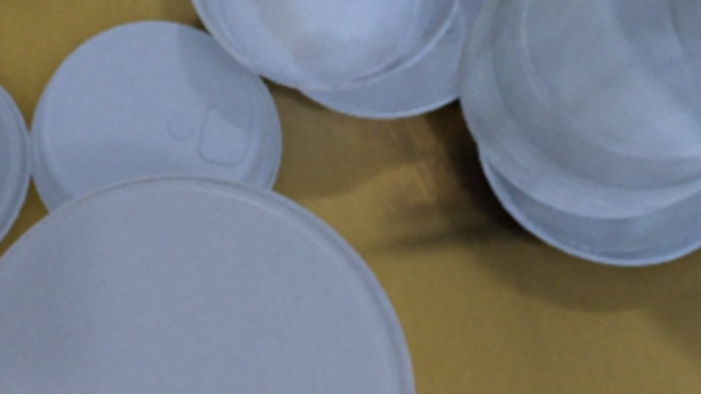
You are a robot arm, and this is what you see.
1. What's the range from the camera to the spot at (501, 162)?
Approx. 22.9 cm.
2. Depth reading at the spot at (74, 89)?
Approx. 21.9 cm.
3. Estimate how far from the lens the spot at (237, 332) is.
Approx. 11.3 cm.
